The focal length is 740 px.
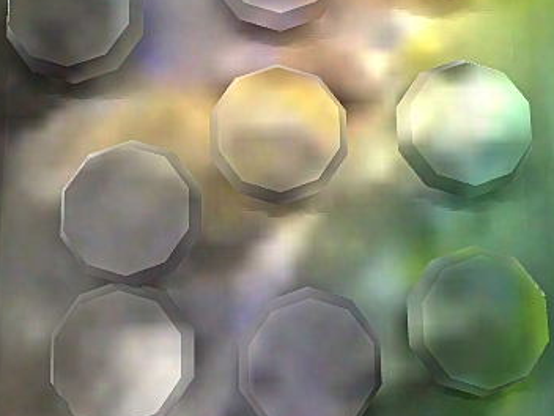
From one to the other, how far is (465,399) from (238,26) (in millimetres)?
44

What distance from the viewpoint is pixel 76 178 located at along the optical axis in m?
0.069

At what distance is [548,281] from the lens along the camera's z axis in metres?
0.073

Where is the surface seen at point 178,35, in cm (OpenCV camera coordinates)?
(-1.0, -1.8, 7.6)

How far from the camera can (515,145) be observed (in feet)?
0.227

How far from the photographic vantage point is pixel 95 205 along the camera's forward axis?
6.8 centimetres

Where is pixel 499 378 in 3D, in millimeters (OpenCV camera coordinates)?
(20, 15, 68)

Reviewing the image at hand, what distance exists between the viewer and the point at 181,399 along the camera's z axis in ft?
0.240

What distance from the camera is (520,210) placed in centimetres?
7.5

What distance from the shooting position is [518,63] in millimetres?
76

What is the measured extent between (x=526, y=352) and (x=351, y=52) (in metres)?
0.034

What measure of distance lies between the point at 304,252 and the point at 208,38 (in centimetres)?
2.4

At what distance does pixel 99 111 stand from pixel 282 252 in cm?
2.4

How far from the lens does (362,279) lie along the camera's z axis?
7.4 centimetres

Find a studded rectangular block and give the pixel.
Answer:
[128, 349]
